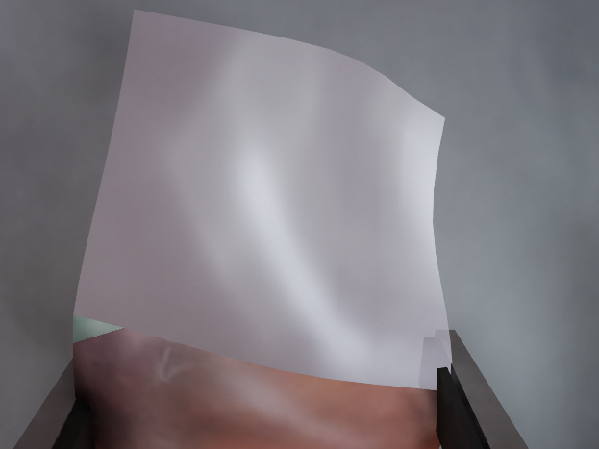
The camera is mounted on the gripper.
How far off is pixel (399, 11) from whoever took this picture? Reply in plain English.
Pixel (399, 11) sits 0.154 metres from the camera.
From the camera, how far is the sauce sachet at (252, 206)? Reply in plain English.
Seen from the camera, the sauce sachet at (252, 206) lies at a depth of 0.092 metres.
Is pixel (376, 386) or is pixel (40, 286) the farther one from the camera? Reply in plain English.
Of pixel (376, 386) and pixel (40, 286), the one farther from the camera is pixel (40, 286).
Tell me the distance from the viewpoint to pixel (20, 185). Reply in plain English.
The distance between the lens and pixel (20, 185) is 0.149 metres.
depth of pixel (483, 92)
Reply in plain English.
Pixel (483, 92) is at a depth of 0.154 metres.
